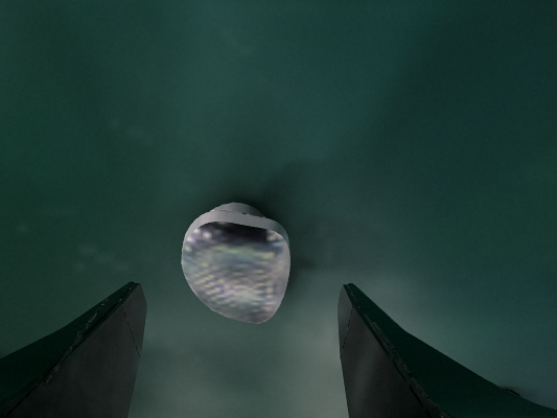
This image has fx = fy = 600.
Range to the white rounded shell located at x=233, y=245?
A. 13.3 cm
B. 7.3 cm
A
Depth reading at the spot at pixel x=260, y=211?
A. 10.6 cm
B. 15.8 cm
C. 4.8 cm
D. 7.1 cm
B
Could you check if the spot at pixel x=536, y=277 is closer to the camera than 8 cm?
A. Yes
B. No
B
What's the range from the camera to the spot at pixel x=551, y=157?
A. 27.8 cm
B. 7.3 cm
C. 54.4 cm
D. 14.2 cm
D
Depth to the spot at pixel x=88, y=0, please.
A. 5.5 cm
B. 23.2 cm
C. 2.7 cm
D. 11.3 cm
D
Which of the two, the spot at pixel x=55, y=5 or the spot at pixel x=395, y=144, is further from the camera?
A. the spot at pixel x=395, y=144
B. the spot at pixel x=55, y=5
A
